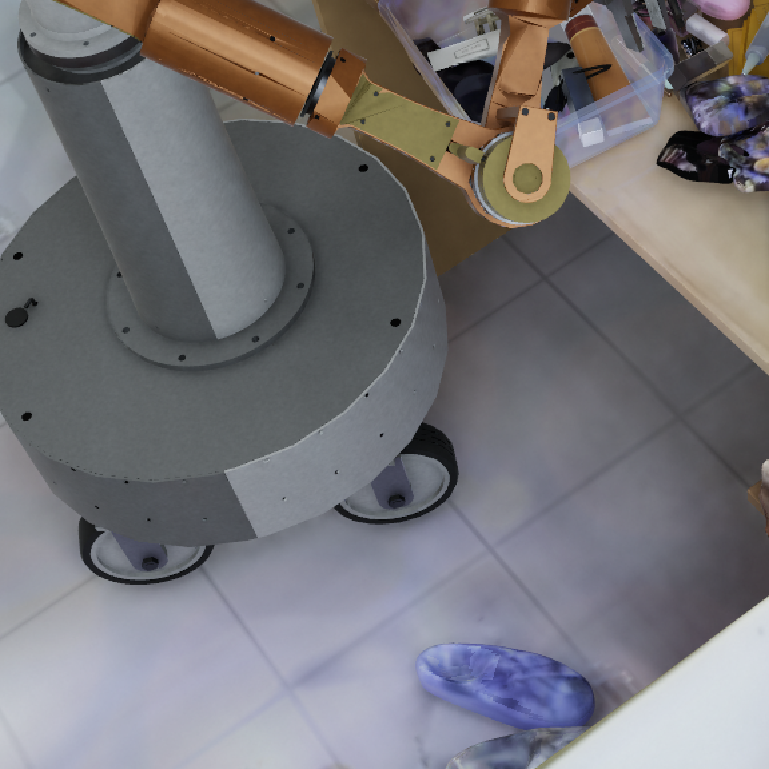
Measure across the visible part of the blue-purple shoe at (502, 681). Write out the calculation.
Physical span ≈ 21.8 cm
Edges: (419, 654), (594, 712)
Apparent span = √((594 − 419)² + (712 − 654)²) = 184 px
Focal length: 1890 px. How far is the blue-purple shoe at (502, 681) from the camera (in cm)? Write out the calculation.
Distance from the camera = focal length × physical span ÷ apparent span = 1890 × 21.8 ÷ 184 = 223.9 cm
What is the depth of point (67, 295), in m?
2.26
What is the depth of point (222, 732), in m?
2.27
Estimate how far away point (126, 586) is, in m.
2.41
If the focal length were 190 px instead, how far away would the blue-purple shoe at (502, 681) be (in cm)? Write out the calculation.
Distance from the camera = focal length × physical span ÷ apparent span = 190 × 21.8 ÷ 184 = 22.5 cm
